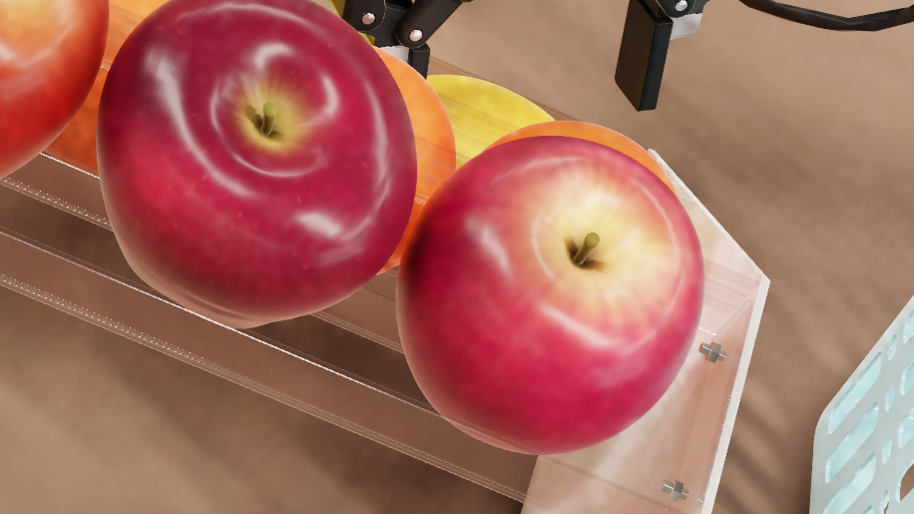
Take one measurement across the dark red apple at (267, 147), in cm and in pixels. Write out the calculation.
Real size ≈ 7.8 cm
Edges: (100, 186), (409, 115)
Size in pixels = √((409 − 100)² + (186 − 115)²) = 317 px
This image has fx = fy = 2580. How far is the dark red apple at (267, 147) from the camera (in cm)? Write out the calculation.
Depth = focal length × real size ÷ size in pixels = 2580 × 7.8 ÷ 317 = 63.5 cm
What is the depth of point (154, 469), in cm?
86.5
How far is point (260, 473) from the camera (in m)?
0.876
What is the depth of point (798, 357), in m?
0.962
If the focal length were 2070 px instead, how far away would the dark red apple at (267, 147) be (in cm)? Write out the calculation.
Depth = focal length × real size ÷ size in pixels = 2070 × 7.8 ÷ 317 = 50.9 cm
